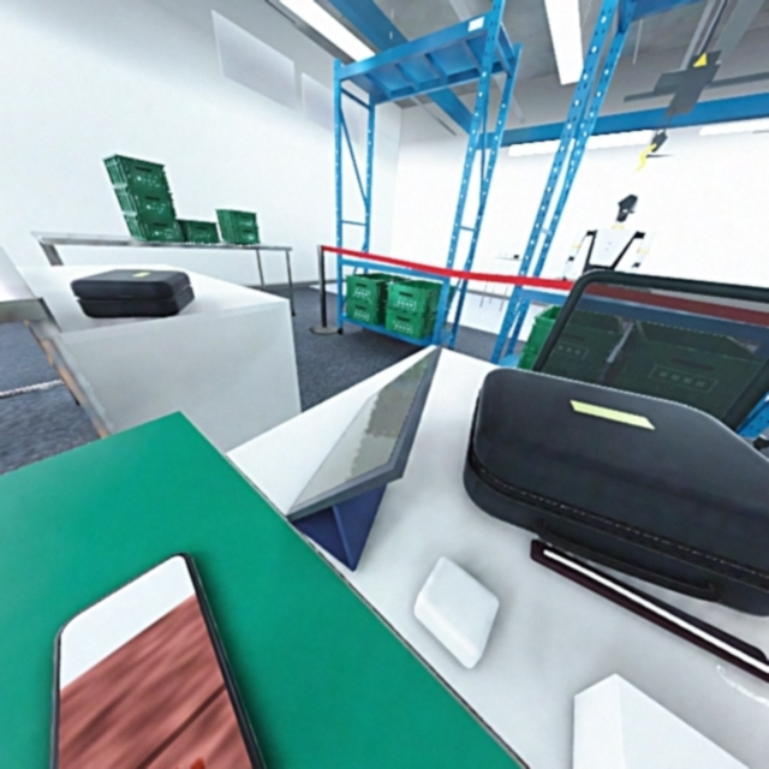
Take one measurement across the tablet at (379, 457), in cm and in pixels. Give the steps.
Physical size ≈ 17.8 cm
Edge pixels: (318, 545), (432, 384)
Size in the image = √((432 - 318)² + (545 - 384)²) = 197 px
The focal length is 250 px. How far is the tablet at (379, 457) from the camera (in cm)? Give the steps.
Distance from the camera = focal length · physical size / size in the image = 250 · 17.8 / 197 = 22.6 cm
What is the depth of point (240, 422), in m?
1.007
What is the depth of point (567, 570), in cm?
21.2
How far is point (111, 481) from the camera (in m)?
0.256
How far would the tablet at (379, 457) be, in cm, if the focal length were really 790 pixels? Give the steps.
Distance from the camera = focal length · physical size / size in the image = 790 · 17.8 / 197 = 71.4 cm
